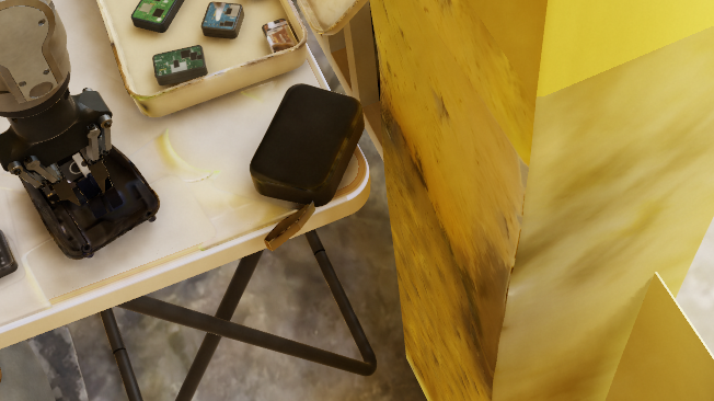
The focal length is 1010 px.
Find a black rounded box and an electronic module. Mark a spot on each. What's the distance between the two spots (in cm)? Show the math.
Black rounded box: at (326, 137), depth ≈ 98.2 cm
Electronic module: at (153, 6), depth ≈ 110.8 cm
Offset across the image ≈ 24.9 cm
Depth offset = 110.8 - 98.2 = 12.6 cm
Total distance = sqrt(offset across the image^2 + depth offset^2) = sqrt(24.9^2 + 12.6^2) = 27.9 cm
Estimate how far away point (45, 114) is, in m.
0.75
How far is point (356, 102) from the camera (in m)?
1.00
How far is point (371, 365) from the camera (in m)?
1.66
